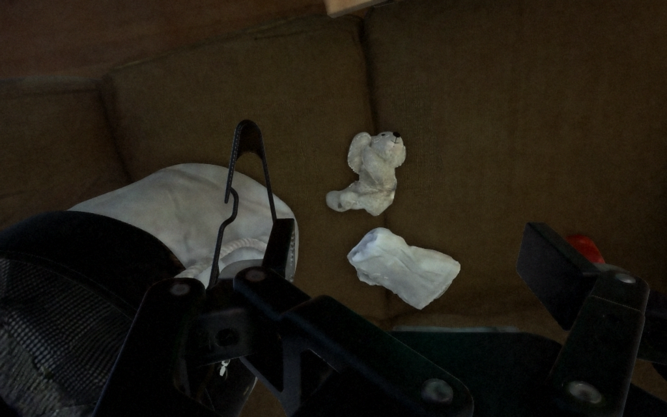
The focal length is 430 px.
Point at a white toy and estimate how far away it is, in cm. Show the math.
Location: (385, 150)
Edge pixels: (356, 209), (378, 134)
Size in pixels = √((378 - 356)² + (209 - 134)²) = 78 px
True size ≈ 14.5 cm
Distance = focal length × true size / size in pixels = 430 × 14.5 / 78 = 79.9 cm
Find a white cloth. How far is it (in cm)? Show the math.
Location: (426, 279)
Edge pixels: (357, 244), (447, 289)
Size in pixels = √((447 - 357)² + (289 - 244)²) = 101 px
True size ≈ 19.8 cm
Distance = focal length × true size / size in pixels = 430 × 19.8 / 101 = 84.3 cm
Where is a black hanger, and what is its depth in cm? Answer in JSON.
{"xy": [252, 143], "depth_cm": 56.8}
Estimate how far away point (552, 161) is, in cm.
75.1
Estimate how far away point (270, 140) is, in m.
0.826
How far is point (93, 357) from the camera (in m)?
0.666
